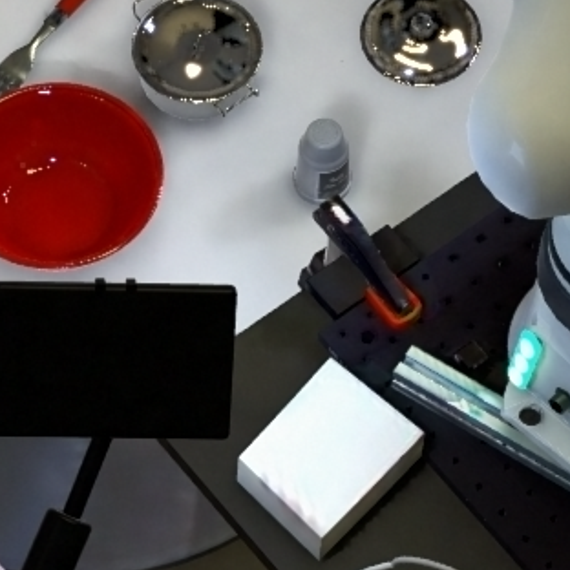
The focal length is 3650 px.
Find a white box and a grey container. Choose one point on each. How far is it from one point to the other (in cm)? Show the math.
White box: pixel (335, 477), depth ≈ 253.4 cm
Grey container: pixel (318, 179), depth ≈ 277.3 cm
Offset in the image plane ≈ 22.9 cm
Depth offset = 277.3 - 253.4 = 23.9 cm
Distance = sqrt(offset in the image plane^2 + depth offset^2) = sqrt(22.9^2 + 23.9^2) = 33.1 cm
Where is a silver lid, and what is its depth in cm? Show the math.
Position in the image: (450, 30)
Edge pixels: (359, 35), (482, 35)
Size in the image = 482 - 359 = 123 px
Physical size ≈ 9.6 cm
Depth = focal length * physical size / size in the image = 3650 * 9.6 / 123 = 284.9 cm
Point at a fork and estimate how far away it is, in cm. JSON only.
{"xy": [15, 64], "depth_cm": 286.8}
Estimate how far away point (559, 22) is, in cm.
220.3
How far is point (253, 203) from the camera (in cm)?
280.7
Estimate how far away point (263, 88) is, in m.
2.851
